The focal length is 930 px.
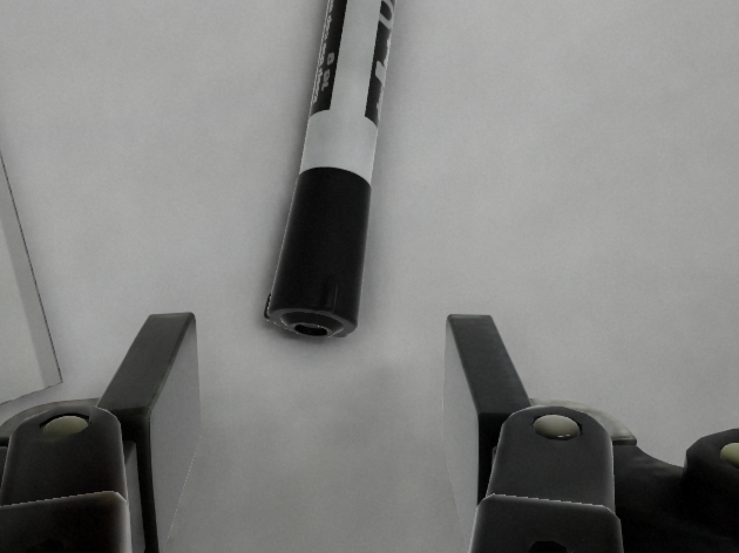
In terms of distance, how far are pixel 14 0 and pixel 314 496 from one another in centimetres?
14.5

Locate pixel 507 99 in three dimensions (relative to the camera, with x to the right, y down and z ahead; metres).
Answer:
(0.033, -0.042, 0.221)

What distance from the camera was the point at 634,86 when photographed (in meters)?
0.22

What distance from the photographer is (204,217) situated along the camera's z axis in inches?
8.25

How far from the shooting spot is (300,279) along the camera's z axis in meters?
0.18

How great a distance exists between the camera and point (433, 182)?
21.3cm

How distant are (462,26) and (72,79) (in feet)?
0.32

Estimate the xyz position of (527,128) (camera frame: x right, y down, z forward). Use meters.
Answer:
(0.037, -0.035, 0.218)

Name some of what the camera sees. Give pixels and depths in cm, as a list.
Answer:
- marker (359,57): 20.4 cm

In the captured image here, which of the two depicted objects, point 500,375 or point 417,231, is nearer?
point 500,375

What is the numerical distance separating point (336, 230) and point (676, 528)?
0.352 ft

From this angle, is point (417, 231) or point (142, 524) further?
point (417, 231)

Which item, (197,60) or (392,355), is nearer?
(392,355)

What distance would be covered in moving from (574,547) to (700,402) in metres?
0.13

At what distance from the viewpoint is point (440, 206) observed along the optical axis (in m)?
0.21

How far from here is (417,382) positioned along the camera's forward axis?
0.645 feet

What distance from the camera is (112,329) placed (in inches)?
7.88

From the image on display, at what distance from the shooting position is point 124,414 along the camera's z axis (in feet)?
0.36
